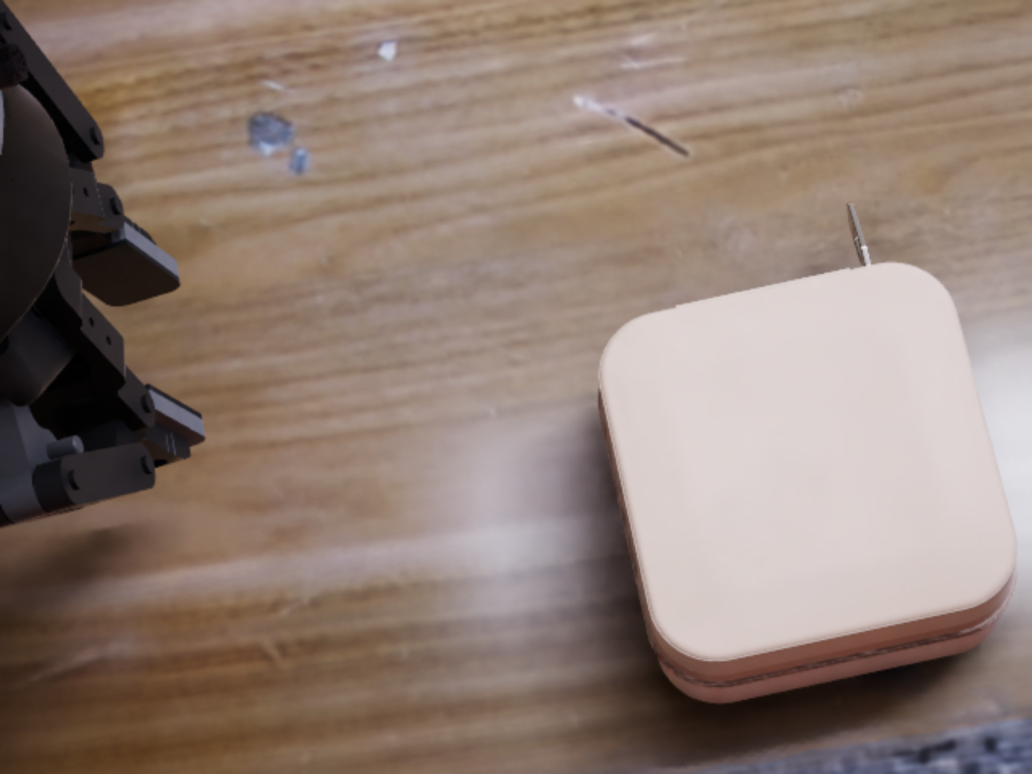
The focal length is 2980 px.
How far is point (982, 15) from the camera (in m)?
0.869
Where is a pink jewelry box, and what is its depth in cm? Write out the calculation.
Location: (852, 492)
Opposite edges: (757, 288), (854, 675)
Size in pixels = sqrt((854 - 757)^2 + (675 - 288)^2) = 399 px
Actual size ≈ 10.6 cm
Distance = focal length * actual size / size in pixels = 2980 * 10.6 / 399 = 79.2 cm
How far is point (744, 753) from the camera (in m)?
0.806
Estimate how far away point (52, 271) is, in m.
0.679
